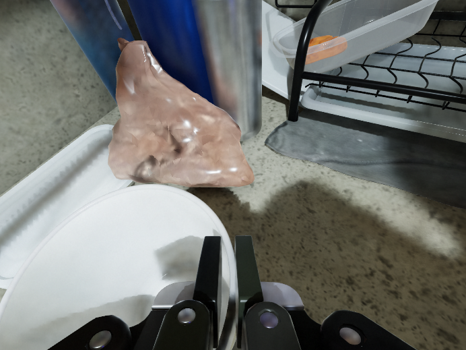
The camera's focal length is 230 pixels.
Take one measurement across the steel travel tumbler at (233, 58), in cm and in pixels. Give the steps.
Real size ~ 7.5 cm
Endpoints: (203, 58), (261, 58)
Apparent size = 261 - 203 = 58 px
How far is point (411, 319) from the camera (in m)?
0.214
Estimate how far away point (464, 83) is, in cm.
34.8
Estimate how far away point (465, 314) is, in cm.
21.1
